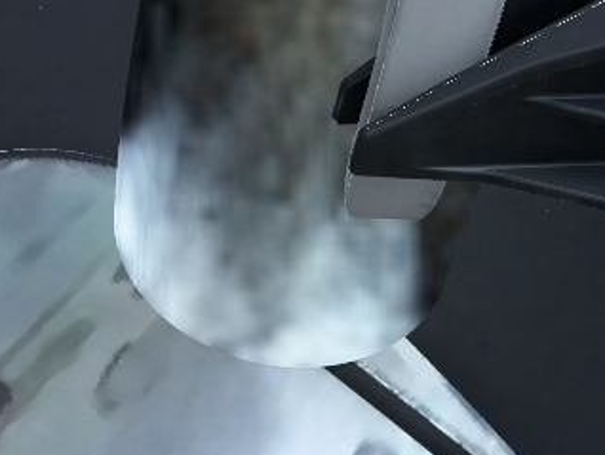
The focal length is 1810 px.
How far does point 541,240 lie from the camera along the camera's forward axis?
0.672 m

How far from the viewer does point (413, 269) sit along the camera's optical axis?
46.2 cm

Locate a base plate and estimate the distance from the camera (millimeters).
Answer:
(8, 334), 571 millimeters

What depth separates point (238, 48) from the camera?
40.2cm

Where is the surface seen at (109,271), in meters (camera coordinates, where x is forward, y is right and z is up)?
(0.594, -0.063, -0.014)

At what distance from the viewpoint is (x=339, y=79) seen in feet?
1.308

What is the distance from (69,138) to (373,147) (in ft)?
1.036

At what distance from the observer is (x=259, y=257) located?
44.6cm

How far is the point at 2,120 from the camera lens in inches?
25.59

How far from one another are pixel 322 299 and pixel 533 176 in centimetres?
10.7

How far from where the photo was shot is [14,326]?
0.574 metres

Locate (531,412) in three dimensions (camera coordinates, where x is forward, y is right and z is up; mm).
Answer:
(623, 80, -64)

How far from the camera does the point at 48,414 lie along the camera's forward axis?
557 millimetres
